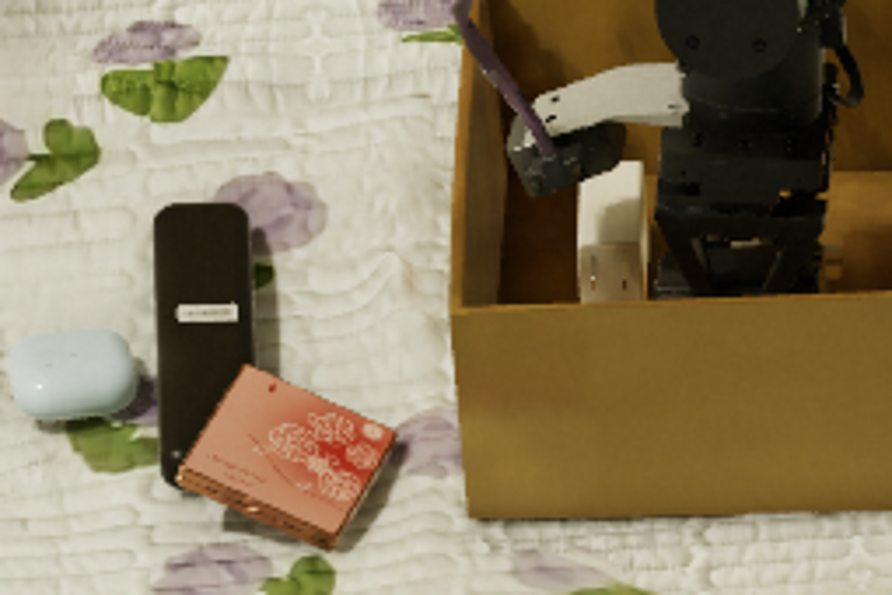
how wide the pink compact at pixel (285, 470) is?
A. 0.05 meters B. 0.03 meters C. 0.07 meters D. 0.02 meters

C. 0.07 meters

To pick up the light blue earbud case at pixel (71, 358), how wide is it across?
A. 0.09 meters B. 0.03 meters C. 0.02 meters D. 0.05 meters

D. 0.05 meters

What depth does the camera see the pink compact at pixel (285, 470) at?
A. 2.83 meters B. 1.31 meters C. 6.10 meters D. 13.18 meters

A. 2.83 meters

